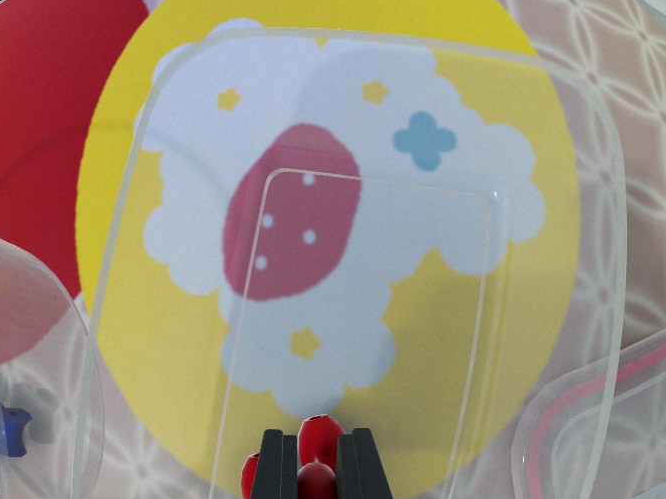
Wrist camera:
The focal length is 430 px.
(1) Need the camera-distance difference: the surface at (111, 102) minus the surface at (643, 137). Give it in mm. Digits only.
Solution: 21
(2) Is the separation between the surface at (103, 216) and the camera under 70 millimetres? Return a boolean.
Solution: false
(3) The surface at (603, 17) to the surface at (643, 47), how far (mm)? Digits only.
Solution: 23
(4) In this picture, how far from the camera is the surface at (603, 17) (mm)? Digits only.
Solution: 145
